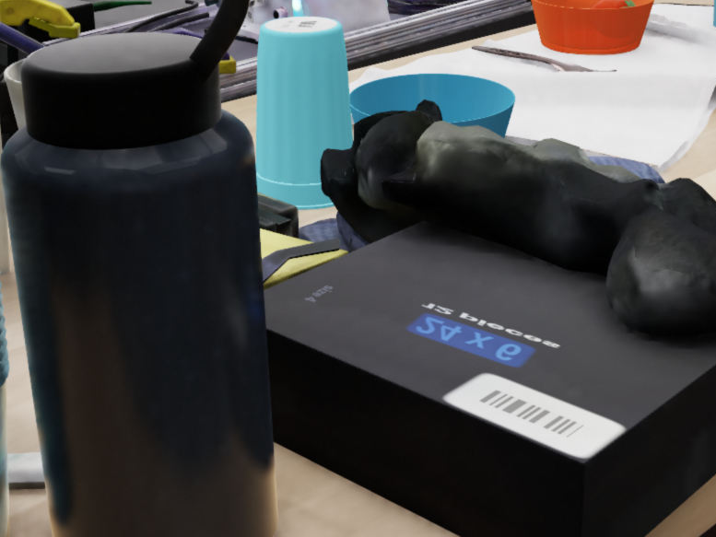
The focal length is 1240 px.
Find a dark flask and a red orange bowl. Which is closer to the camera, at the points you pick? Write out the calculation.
Dark flask: at (190, 406), depth ≈ 42.4 cm
Red orange bowl: at (573, 17), depth ≈ 116.6 cm
Comparison: 42.4 < 116.6
Answer: dark flask
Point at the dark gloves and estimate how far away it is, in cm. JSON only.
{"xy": [378, 190], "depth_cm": 65.1}
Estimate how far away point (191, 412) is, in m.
0.425
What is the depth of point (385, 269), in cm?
58.7
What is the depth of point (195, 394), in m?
0.424
